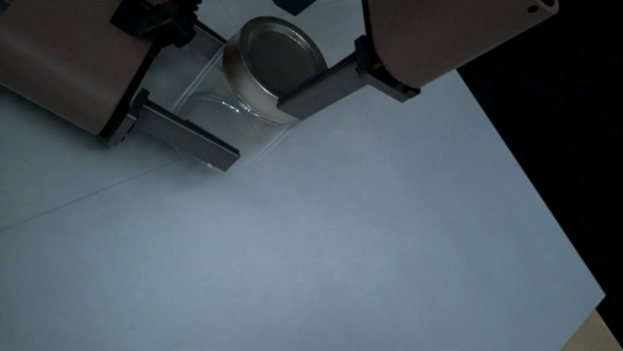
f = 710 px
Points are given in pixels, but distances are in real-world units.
Going straight from the spot at pixel (x=265, y=250) to the spot at pixel (x=483, y=165) covers 29.8 centimetres.
From where the picture was taken, the spot at pixel (x=3, y=26) is about 41.6 centimetres away.
The vector from the spot at pixel (x=149, y=330) to the spot at pixel (x=90, y=278) has a length of 4.9 centimetres.
The vector from the spot at pixel (x=3, y=26) to the spot at pixel (x=507, y=120) has a length of 127.6 centimetres.
In the comparison between the spot at pixel (x=483, y=165) and the spot at pixel (x=90, y=278), the closer to the camera is the spot at pixel (x=90, y=278).
The spot at pixel (x=265, y=250) sits 52.4 centimetres from the camera.
The spot at pixel (x=149, y=330) has a depth from the camera of 44.7 centimetres.
The spot at pixel (x=190, y=324) is at a depth of 46.4 centimetres.
